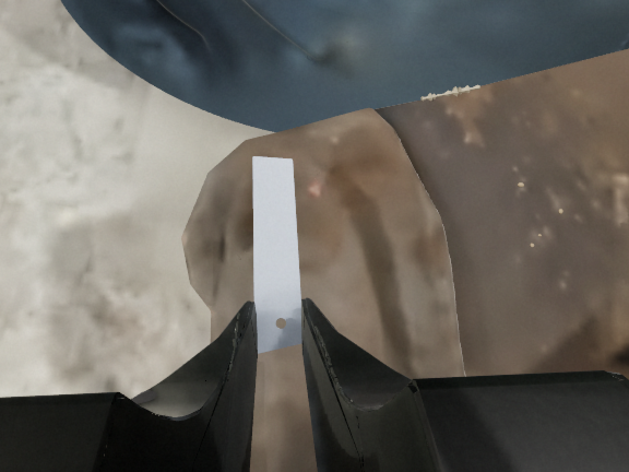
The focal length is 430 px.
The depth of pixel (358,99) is 59.9 centimetres.
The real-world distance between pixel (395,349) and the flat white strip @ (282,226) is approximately 8.5 centimetres.
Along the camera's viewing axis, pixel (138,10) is 60.8 centimetres out.
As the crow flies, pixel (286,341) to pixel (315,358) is 4.3 centimetres.
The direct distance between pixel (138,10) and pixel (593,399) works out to 71.7 centimetres.
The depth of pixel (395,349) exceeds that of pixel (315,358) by 9.4 centimetres.
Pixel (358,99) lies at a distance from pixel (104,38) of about 39.3 centimetres.
